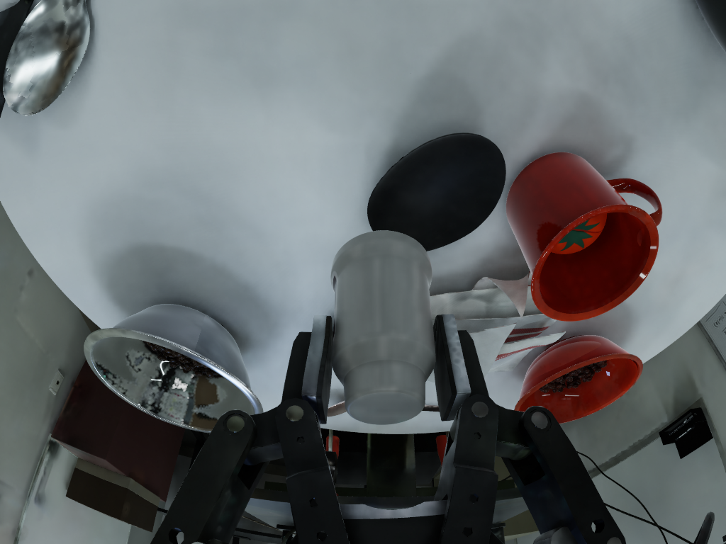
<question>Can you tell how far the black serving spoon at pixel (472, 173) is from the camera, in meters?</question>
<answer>0.211</answer>
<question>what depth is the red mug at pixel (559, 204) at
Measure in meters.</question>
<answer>0.183</answer>
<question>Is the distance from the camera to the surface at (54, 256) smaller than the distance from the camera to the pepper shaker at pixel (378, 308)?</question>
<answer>No.</answer>
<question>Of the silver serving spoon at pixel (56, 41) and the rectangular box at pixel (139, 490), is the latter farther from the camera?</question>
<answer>Yes.</answer>
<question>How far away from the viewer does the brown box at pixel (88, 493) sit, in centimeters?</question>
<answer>113.8</answer>
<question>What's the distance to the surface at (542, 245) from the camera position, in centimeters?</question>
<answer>18.6</answer>
